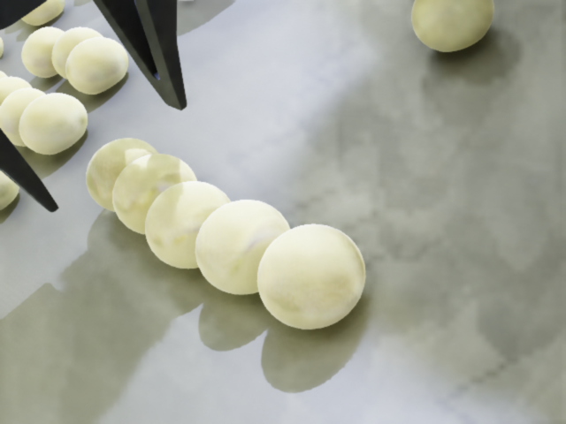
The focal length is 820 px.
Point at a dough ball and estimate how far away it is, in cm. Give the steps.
Pixel: (111, 64)
Opposite edges: (68, 78), (124, 50)
Span in the image = √((124 − 68)² + (78 − 50)²) = 63 px
True span ≈ 3.4 cm
Distance = focal length × true span / span in the image = 820 × 3.4 / 63 = 44.3 cm
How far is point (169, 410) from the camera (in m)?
0.245
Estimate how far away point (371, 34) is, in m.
0.370
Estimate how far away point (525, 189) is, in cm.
25.4
